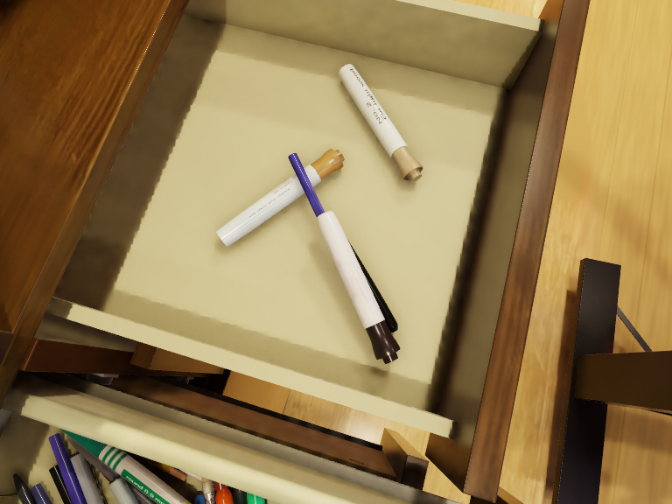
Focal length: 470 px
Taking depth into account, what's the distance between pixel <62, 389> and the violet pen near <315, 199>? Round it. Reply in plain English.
Around 22 centimetres.
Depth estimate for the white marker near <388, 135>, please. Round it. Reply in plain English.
Close to 38 centimetres.
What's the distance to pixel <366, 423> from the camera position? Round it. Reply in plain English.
125 centimetres from the camera.
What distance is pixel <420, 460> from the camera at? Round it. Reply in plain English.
The camera is 35 centimetres from pixel <420, 460>.
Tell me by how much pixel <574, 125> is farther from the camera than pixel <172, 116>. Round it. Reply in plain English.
I'd say 105 centimetres.
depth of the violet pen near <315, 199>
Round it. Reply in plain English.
Close to 37 centimetres.
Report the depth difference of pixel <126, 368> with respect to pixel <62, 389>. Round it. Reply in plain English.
5 centimetres more distance.
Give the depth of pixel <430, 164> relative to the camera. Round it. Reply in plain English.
Estimated at 39 centimetres.
